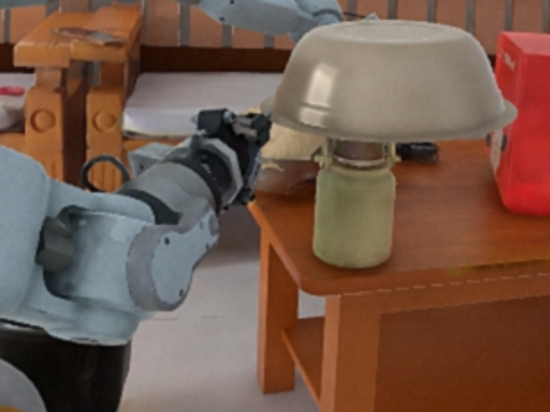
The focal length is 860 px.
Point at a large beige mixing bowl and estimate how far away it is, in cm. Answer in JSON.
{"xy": [392, 85], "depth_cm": 78.9}
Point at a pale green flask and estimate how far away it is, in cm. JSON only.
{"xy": [347, 216], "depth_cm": 109.5}
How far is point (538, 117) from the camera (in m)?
1.317
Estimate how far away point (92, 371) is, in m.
1.327
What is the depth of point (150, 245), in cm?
55.5
